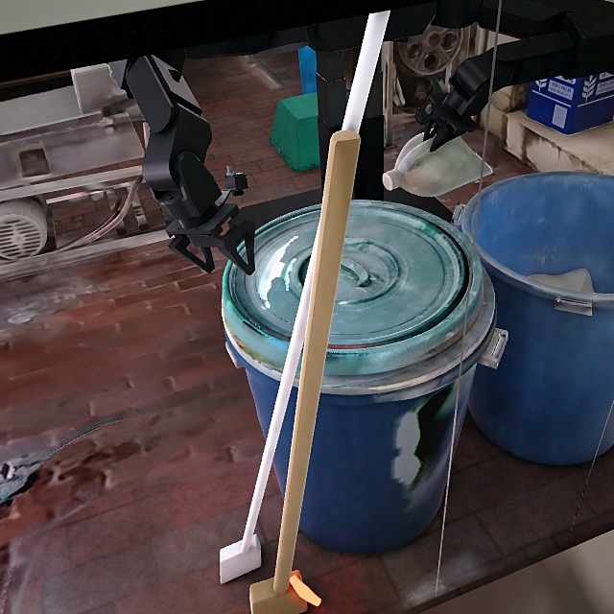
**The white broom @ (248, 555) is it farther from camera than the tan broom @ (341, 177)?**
yes

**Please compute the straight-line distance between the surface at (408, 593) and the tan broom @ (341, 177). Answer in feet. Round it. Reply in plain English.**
approx 3 feet

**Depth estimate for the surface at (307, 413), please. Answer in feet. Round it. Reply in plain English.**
3 feet, roughly.

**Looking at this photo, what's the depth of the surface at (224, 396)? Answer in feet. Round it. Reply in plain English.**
Estimated at 6 feet.

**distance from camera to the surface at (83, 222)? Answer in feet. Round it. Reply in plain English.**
Roughly 8 feet from the viewpoint.

